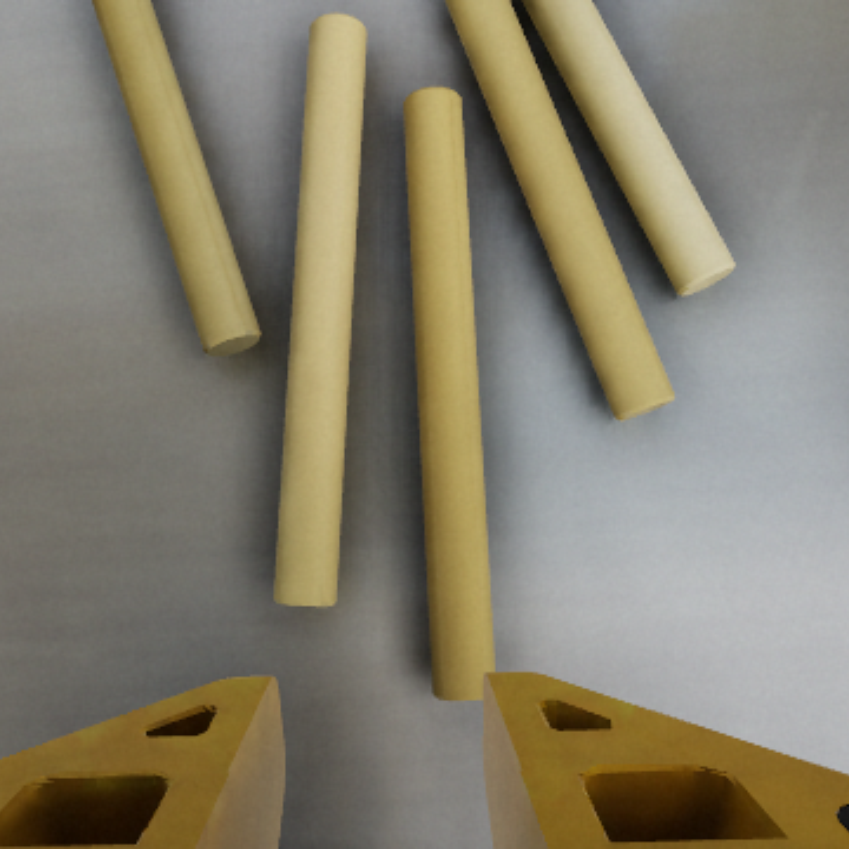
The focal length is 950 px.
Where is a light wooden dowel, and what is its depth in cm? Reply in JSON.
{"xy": [324, 402], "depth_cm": 13.9}
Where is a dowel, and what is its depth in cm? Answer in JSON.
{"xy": [456, 418], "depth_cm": 13.7}
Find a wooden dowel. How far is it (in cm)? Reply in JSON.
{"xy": [178, 206], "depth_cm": 14.5}
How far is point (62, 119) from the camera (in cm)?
15.9
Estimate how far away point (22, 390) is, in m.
0.153
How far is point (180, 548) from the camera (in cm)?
14.7
